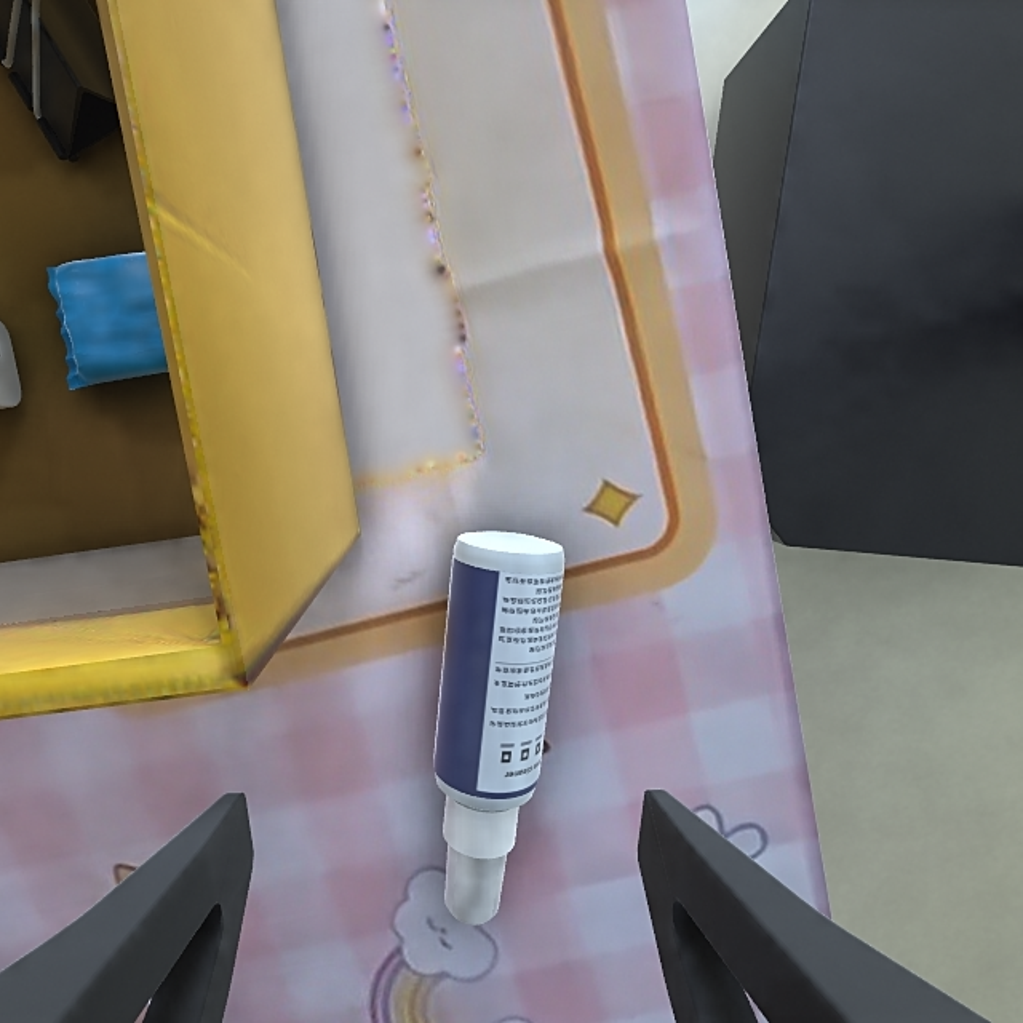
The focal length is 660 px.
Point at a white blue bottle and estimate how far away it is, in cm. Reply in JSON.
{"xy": [477, 660], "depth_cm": 17.8}
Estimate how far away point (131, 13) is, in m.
0.082
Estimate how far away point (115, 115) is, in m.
0.184
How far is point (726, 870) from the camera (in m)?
0.076
